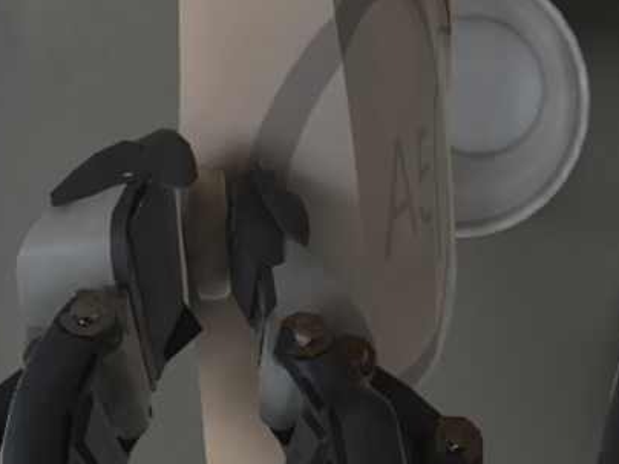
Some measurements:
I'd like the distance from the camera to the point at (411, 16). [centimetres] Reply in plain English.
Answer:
I'd estimate 17.6 cm.
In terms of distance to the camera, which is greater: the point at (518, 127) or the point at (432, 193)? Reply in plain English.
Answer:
The point at (518, 127) is the more distant one.
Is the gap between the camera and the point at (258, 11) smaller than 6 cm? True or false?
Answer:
false
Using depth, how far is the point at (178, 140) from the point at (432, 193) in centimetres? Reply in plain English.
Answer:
Just about 12.6 cm.
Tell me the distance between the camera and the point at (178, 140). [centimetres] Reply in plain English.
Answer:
Around 9.5 cm.
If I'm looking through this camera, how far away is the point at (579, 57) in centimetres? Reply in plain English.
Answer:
That's 41.0 cm.
